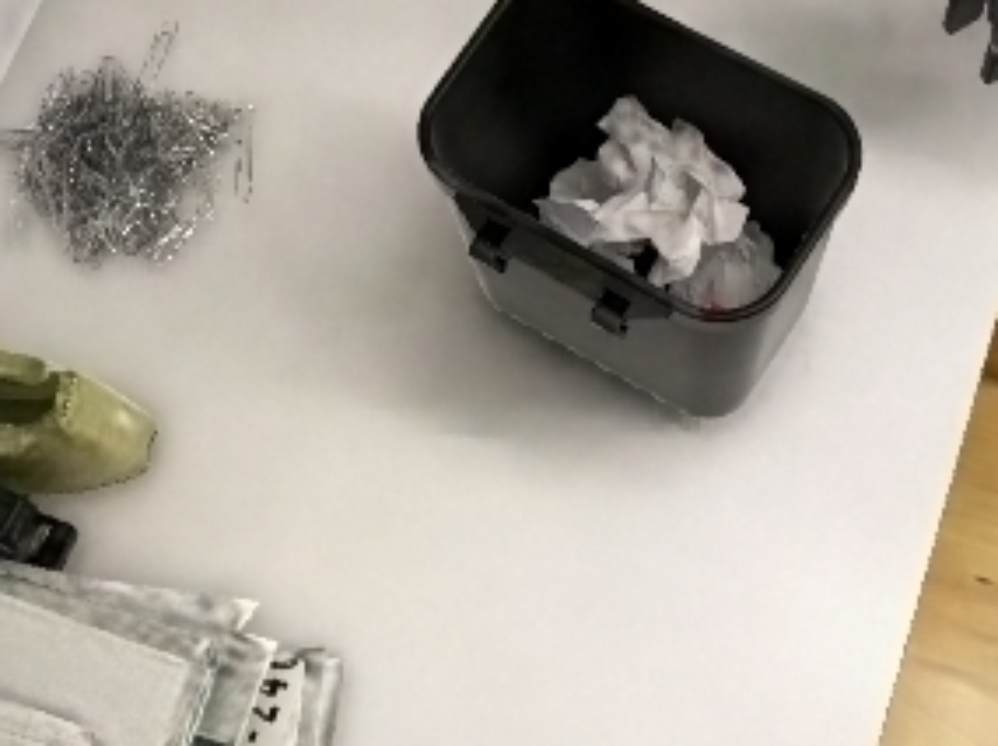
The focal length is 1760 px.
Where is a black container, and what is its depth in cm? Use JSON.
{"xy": [593, 33], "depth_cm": 86.0}
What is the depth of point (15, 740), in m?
0.794
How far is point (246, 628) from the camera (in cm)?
90.8
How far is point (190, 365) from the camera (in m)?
0.958
